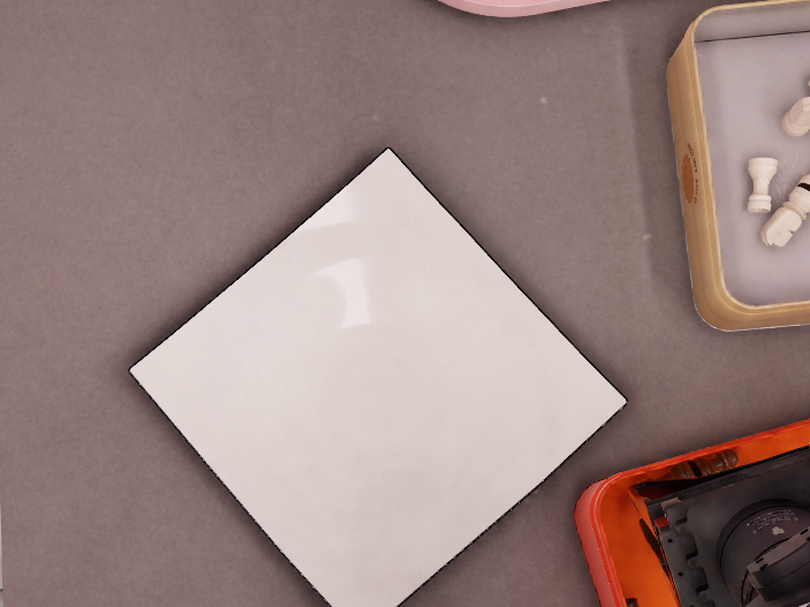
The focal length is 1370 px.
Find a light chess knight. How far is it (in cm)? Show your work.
Location: (803, 200)
Edges: (766, 245), (809, 192)
Apparent size = √((809 - 766)² + (245 - 192)²) = 68 px
Actual size ≈ 3.9 cm
Depth = focal length × actual size / apparent size = 1370 × 3.9 / 68 = 78.6 cm
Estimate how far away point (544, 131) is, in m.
0.85
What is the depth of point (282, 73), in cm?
86.6
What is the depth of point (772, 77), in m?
0.84
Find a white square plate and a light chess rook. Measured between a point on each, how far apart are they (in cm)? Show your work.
White square plate: at (475, 394), depth ≈ 82.1 cm
Light chess rook: at (757, 199), depth ≈ 82.2 cm
Offset in the image plane ≈ 20.6 cm
Depth offset = 82.2 - 82.1 = 0.1 cm
Straight-line distance = √(offset in the image plane² + depth offset²) = √(20.6² + 0.1²) = 20.6 cm
